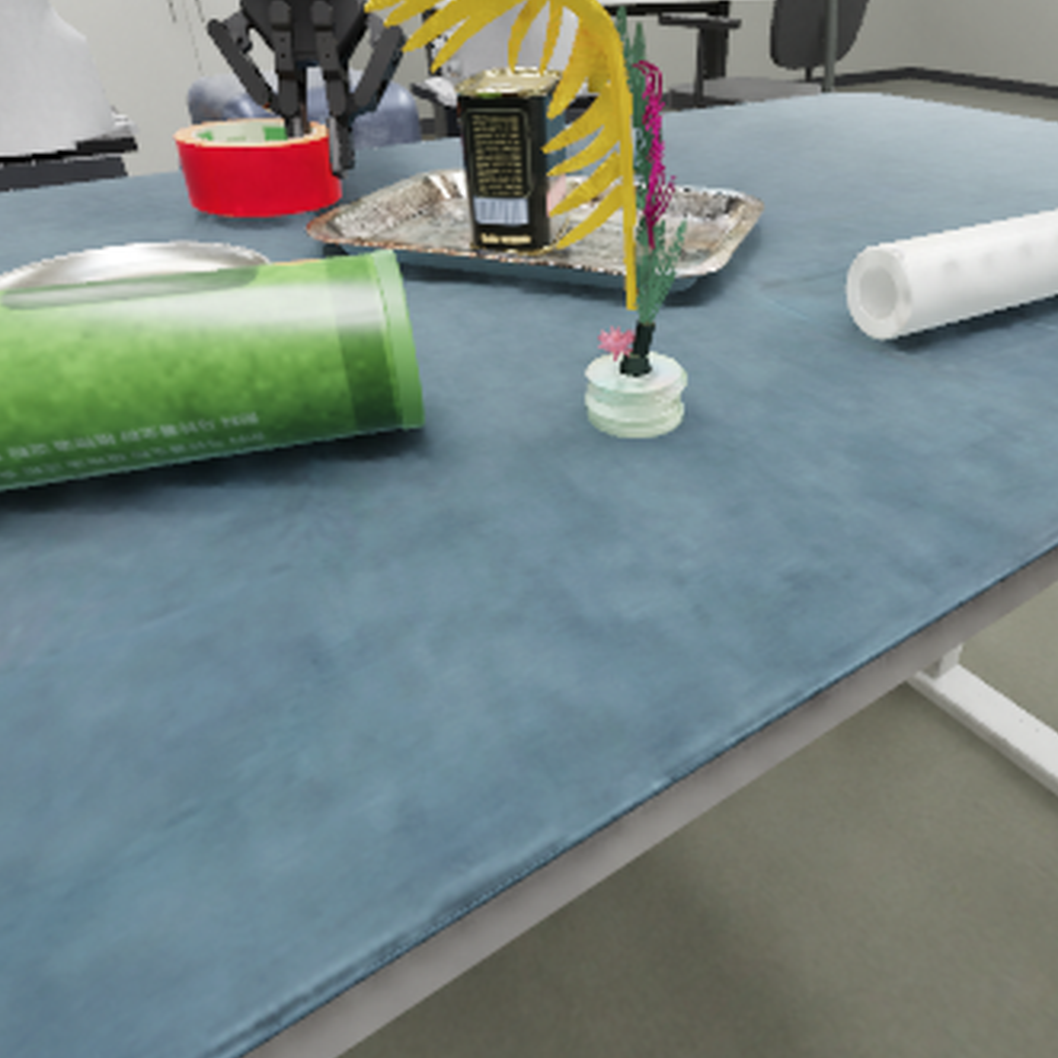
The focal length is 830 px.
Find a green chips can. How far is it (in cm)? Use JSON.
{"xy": [295, 365], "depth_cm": 27.5}
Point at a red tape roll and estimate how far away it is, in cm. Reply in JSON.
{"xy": [231, 177], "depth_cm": 54.1}
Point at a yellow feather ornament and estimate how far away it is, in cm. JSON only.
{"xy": [650, 388], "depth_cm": 31.4}
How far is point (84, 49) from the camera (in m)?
0.734
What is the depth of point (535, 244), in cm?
49.4
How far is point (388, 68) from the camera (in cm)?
57.1
